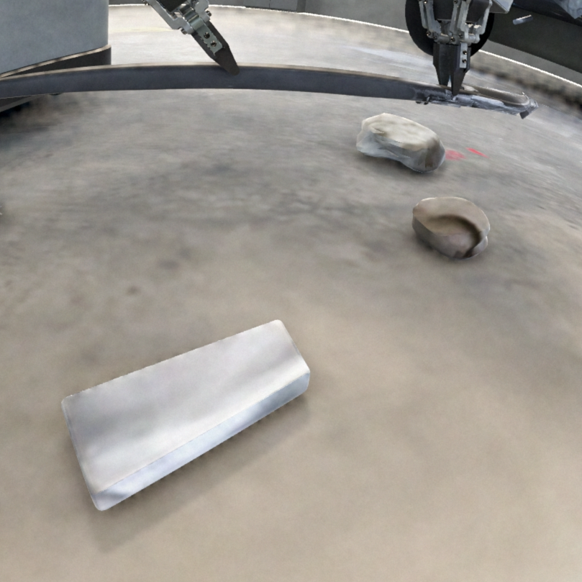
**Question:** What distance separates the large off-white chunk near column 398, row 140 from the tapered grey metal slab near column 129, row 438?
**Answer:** ~46.6 cm

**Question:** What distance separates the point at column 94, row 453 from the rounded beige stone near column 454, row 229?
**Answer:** ~31.6 cm

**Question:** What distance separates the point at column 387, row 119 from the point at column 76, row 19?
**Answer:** ~47.9 cm

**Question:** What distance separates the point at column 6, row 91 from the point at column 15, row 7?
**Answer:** ~25.1 cm

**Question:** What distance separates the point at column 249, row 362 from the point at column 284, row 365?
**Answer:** ~1.8 cm

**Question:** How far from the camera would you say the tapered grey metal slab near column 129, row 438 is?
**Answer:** ~19.0 cm

